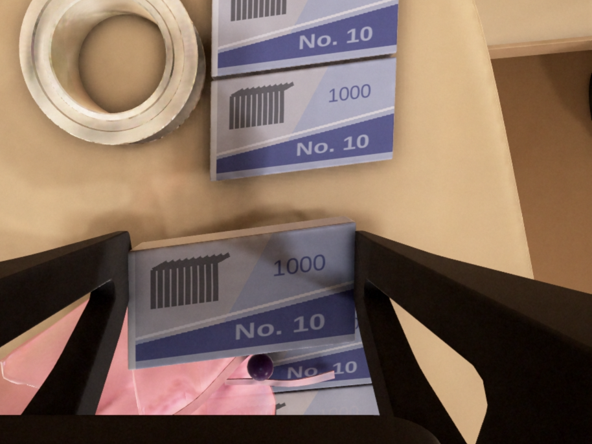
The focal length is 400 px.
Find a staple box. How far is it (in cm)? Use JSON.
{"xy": [206, 296], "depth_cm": 10.6}
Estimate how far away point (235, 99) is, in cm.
12.9
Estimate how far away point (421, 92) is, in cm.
14.2
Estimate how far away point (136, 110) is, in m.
0.124
